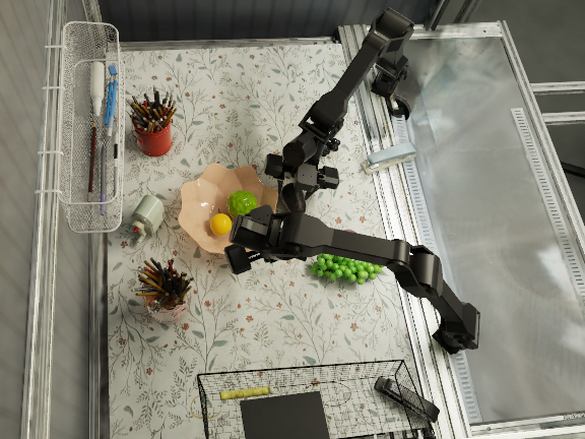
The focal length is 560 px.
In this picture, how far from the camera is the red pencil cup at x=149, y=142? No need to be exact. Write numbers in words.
One hundred forty centimetres.
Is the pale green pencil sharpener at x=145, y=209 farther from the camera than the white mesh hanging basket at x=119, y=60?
Yep.
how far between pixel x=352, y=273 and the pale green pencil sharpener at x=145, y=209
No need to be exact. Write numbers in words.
Fifty-two centimetres.
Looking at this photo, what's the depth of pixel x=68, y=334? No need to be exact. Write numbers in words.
One hundred eight centimetres.
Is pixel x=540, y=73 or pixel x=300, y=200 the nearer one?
Pixel x=300, y=200.
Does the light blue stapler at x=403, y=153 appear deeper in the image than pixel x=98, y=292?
Yep.
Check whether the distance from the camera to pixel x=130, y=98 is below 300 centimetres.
Yep.
